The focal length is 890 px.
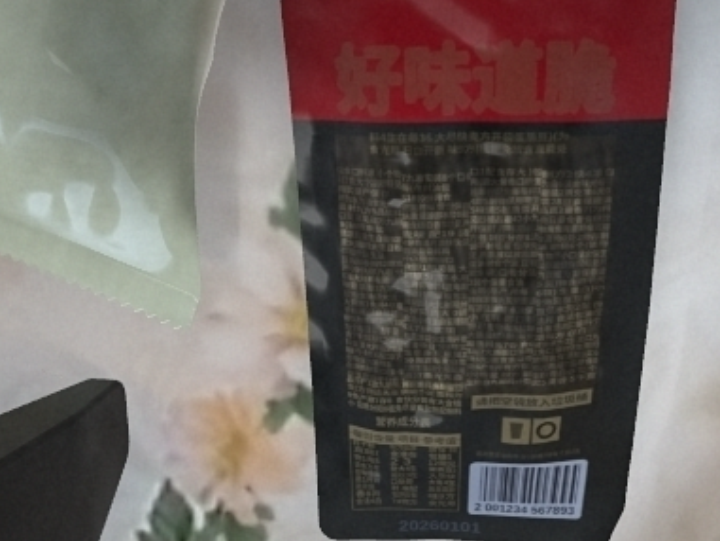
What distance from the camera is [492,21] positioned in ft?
0.581

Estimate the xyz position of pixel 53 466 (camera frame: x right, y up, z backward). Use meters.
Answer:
(-0.031, -0.020, -0.089)

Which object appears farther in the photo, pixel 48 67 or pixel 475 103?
pixel 475 103

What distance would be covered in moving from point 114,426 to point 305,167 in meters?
0.097

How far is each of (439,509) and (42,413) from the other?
145 mm

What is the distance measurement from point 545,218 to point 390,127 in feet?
0.125

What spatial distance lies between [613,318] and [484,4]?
0.075 meters

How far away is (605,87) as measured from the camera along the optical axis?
0.180 meters

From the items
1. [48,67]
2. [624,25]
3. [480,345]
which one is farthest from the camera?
[480,345]

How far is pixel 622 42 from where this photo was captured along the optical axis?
6.95 inches

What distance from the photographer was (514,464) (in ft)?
0.690

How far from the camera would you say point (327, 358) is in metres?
0.207

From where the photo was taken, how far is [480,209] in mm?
188

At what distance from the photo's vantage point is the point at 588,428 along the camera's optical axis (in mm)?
210

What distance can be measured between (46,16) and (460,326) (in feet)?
0.341

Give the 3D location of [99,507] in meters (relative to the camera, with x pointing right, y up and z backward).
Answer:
(-0.030, -0.027, -0.100)

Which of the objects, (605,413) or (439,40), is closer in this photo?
(439,40)

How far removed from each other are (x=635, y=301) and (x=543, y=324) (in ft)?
0.073

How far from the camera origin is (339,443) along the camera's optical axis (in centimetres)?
21.5

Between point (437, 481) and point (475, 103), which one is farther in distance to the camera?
point (437, 481)

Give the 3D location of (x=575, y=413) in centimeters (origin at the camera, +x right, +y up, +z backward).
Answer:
(5.0, -3.3, -20.8)

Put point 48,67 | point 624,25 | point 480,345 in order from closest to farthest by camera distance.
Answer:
1. point 48,67
2. point 624,25
3. point 480,345

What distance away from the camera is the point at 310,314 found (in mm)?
203
